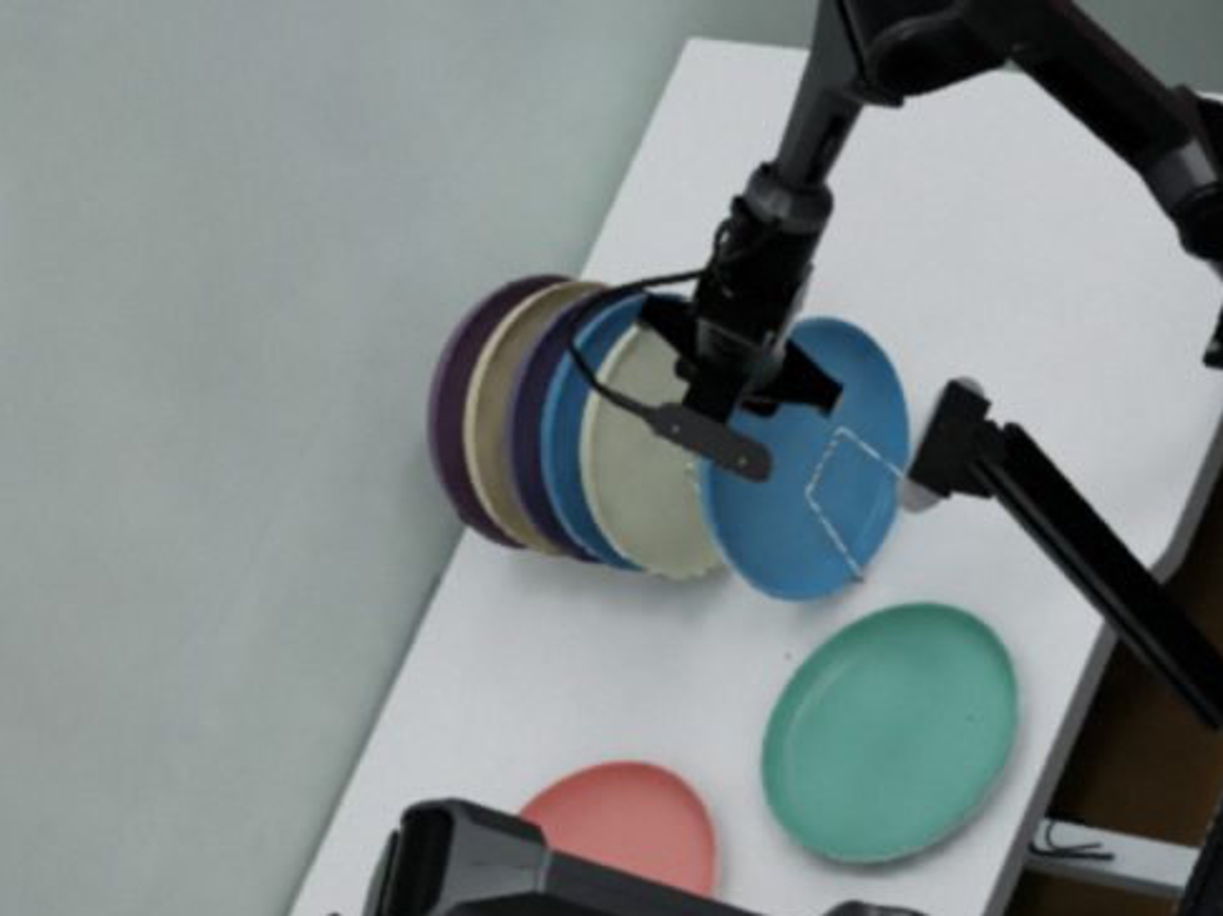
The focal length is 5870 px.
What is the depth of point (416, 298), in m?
4.253
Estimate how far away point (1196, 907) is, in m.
3.760
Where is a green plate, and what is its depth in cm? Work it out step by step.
Pixel: (851, 766)
Edges: (789, 835), (993, 630)
Apparent size = sqrt((993 - 789)^2 + (835 - 630)^2) = 289 px
Actual size ≈ 19.8 cm
Distance = focal length * actual size / apparent size = 5870 * 19.8 / 289 = 402.2 cm
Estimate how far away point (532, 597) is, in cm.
426.7
